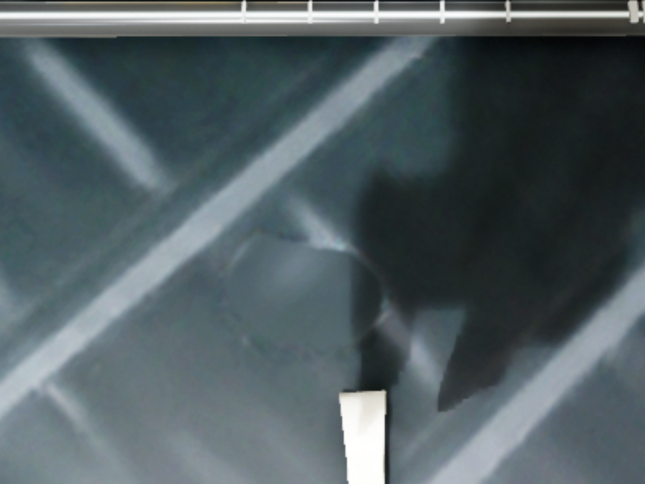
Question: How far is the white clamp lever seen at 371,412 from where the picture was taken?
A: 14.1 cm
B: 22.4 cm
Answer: B

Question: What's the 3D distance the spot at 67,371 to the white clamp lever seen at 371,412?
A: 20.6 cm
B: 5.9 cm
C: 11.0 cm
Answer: C

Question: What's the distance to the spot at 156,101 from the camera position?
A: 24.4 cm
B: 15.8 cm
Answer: A

